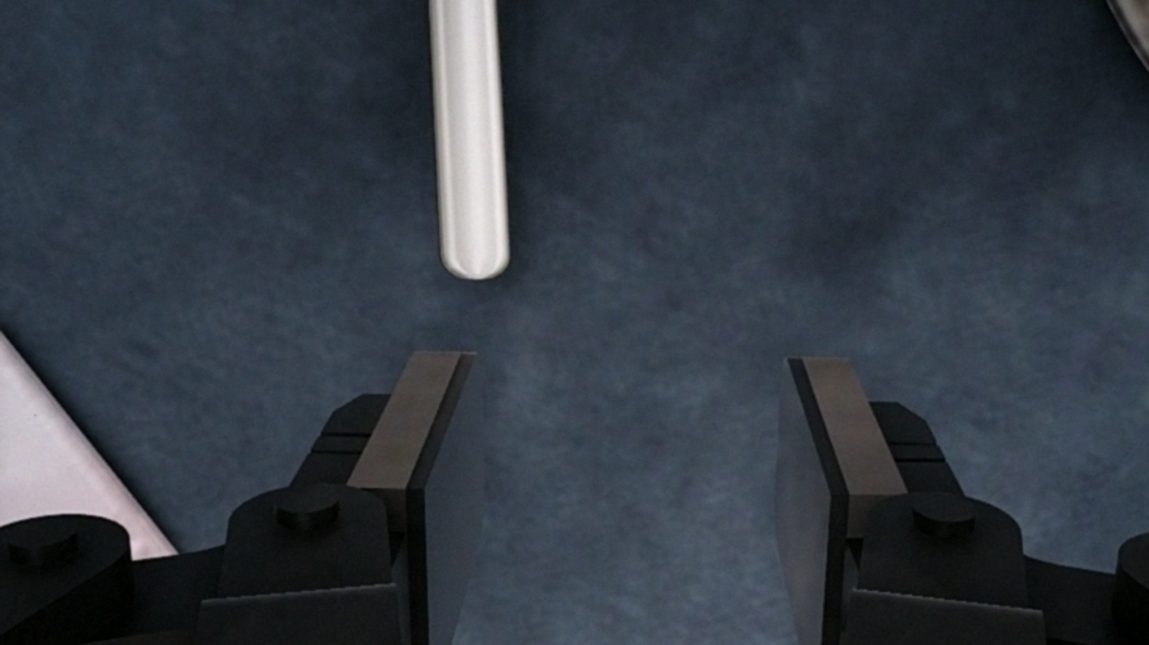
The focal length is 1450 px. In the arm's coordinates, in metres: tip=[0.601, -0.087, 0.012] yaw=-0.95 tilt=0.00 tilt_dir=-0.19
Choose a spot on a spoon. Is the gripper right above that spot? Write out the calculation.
Spoon: at (460, 110)
Spot straight below the gripper: (632, 321)
Offset right in the image ≈ -0.023 m
Offset up in the image ≈ 0.030 m
Image right, in the arm's axes = (cos(yaw), sin(yaw)) = (cos(-0.95), sin(-0.95)) = (0.582, -0.813)
Image up, in the arm's axes = (-sin(yaw), cos(yaw)) = (0.813, 0.582)
Move = offset right * image right + offset up * image up = -0.023 * (0.582, -0.813) + 0.030 * (0.813, 0.582) = (0.011, 0.036) m
Goal = tip + move = (0.601, -0.087) + (0.011, 0.036) = (0.612, -0.051) m
Length of the move = sqrt(0.011^2 + 0.036^2) = 0.038 m
Lined up (within 0.02 m)? 0.038 >= 0.02, so no
